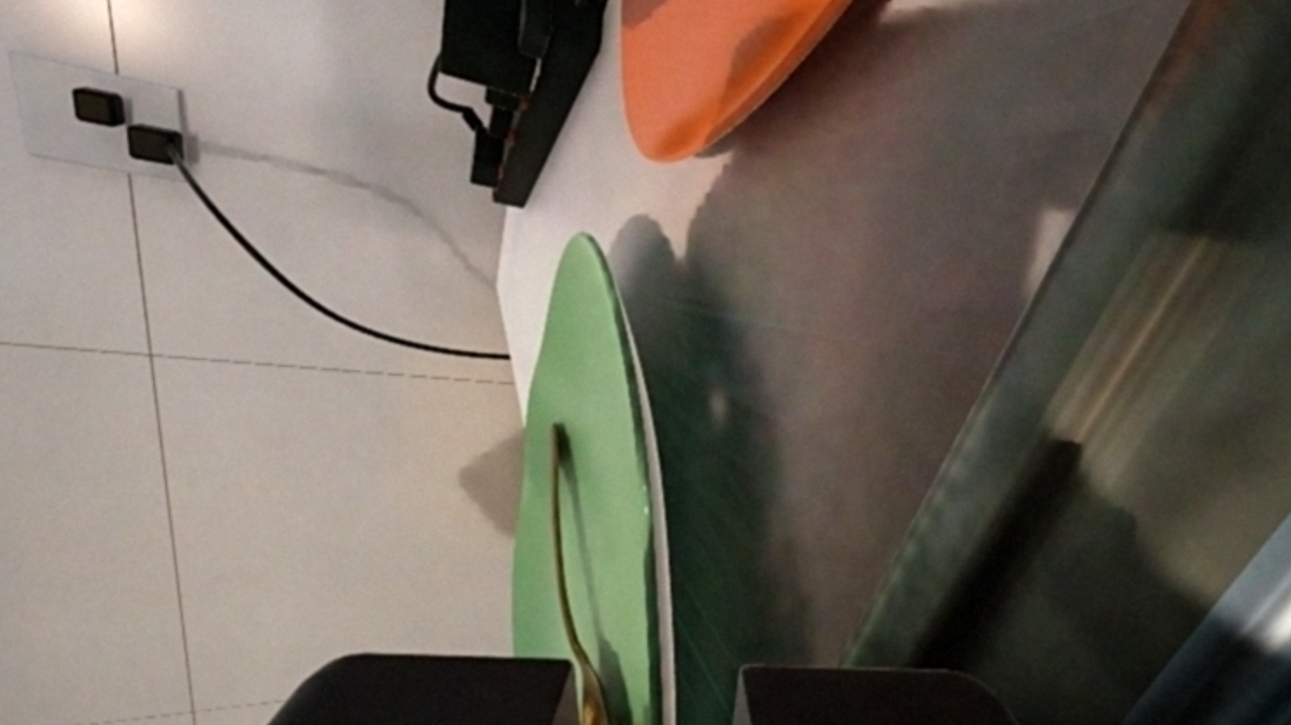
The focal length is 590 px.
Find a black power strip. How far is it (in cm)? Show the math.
Position in the image: (536, 86)
Opposite edges: (438, 69), (585, 81)
Span in the image = √((585 - 438)² + (81 - 69)²) = 147 px
True span ≈ 8.6 cm
Depth = focal length · true span / span in the image = 590 · 8.6 / 147 = 34.5 cm
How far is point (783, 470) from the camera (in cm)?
14.2
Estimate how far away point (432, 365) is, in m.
0.792
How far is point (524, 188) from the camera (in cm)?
52.5
